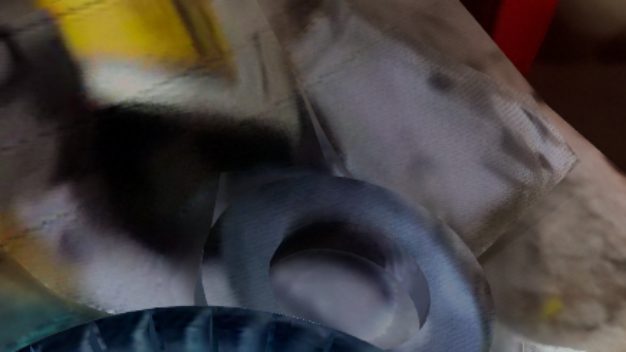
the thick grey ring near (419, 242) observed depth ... 0.368 m
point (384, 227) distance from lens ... 0.369 m
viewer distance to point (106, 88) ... 0.373 m
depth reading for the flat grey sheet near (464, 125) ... 0.419 m
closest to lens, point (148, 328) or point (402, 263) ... point (148, 328)
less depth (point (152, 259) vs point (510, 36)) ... point (152, 259)
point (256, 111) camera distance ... 0.404 m
